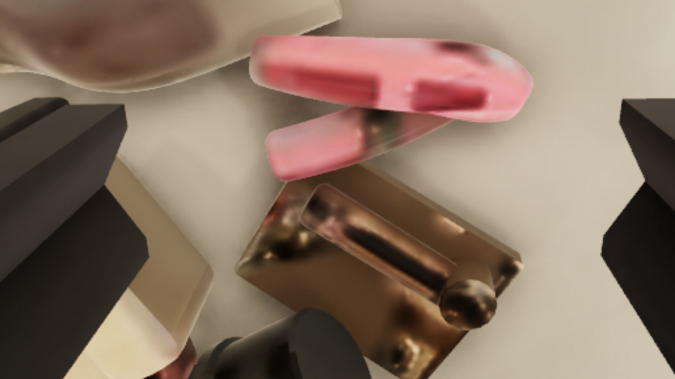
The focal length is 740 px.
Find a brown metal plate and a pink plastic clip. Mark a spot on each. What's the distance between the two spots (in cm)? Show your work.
Brown metal plate: pixel (333, 249), depth ≈ 16.3 cm
Pink plastic clip: pixel (452, 76), depth ≈ 13.9 cm
Difference across the image ≈ 3.9 cm
Depth difference = 16.3 - 13.9 = 2.4 cm
Total distance = sqrt(difference across the image^2 + depth difference^2) = sqrt(3.9^2 + 2.4^2) = 4.6 cm
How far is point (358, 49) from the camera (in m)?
0.14
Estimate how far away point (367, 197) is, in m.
0.16
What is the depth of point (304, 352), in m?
0.15
